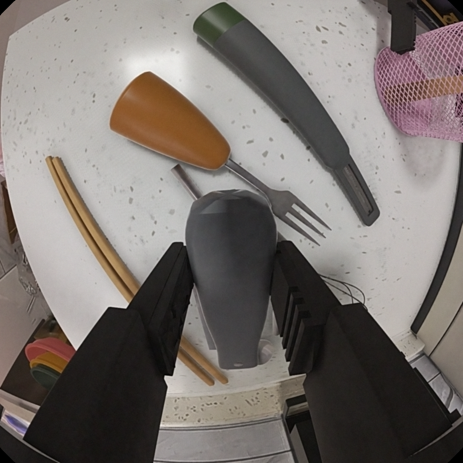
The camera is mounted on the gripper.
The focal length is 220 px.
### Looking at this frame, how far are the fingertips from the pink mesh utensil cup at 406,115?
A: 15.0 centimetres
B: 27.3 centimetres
A

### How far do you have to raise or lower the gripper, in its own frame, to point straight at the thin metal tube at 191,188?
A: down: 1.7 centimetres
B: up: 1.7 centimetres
B

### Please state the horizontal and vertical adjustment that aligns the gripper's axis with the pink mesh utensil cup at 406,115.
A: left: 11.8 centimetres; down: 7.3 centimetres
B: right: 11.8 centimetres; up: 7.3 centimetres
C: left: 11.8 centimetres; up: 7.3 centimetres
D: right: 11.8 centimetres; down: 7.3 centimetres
B

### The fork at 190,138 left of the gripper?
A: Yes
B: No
A

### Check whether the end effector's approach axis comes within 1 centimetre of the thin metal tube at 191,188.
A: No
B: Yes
A

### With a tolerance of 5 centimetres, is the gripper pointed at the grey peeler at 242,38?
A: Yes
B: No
B

